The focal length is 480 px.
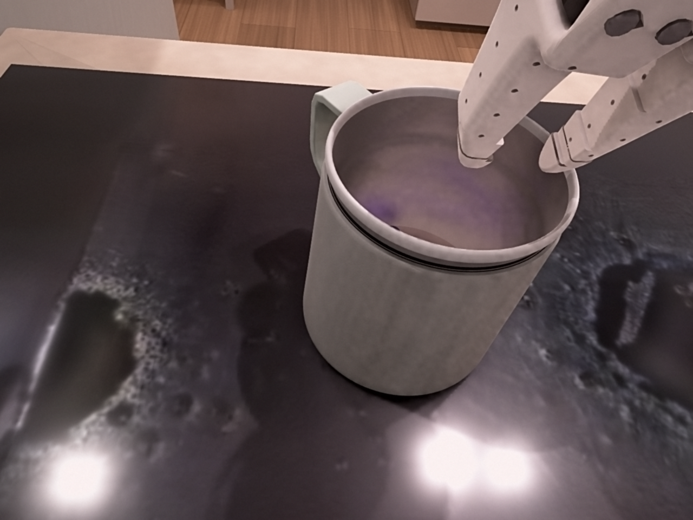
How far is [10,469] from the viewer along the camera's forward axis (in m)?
0.180

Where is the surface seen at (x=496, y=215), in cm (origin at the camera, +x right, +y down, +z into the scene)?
(6.6, -1.9, 21.2)

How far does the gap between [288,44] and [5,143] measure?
1729 mm

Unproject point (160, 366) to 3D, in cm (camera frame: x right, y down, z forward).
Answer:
(-8.1, 4.7, 21.1)

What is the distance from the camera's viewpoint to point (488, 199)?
213 mm

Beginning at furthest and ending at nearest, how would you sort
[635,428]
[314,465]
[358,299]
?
1. [635,428]
2. [314,465]
3. [358,299]

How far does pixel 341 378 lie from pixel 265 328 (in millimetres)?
43

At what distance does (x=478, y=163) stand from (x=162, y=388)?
0.156 meters

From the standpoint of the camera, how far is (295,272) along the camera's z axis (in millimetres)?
250

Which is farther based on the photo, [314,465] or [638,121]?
[314,465]

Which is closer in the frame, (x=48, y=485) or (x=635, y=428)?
(x=48, y=485)

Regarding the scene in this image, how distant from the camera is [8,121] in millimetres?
302

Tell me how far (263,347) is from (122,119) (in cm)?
19.3

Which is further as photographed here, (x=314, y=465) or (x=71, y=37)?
(x=71, y=37)

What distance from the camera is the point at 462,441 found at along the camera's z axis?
7.99 inches

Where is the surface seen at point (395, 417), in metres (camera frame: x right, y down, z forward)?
(0.021, 0.067, 0.206)

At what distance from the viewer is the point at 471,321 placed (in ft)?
0.546

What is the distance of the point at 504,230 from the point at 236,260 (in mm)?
132

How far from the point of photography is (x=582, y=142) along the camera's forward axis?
143 mm

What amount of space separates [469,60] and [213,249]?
1897mm

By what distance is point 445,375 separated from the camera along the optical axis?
19.8 centimetres

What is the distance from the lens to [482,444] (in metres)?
0.203

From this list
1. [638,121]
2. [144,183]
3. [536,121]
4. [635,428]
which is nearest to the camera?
[638,121]
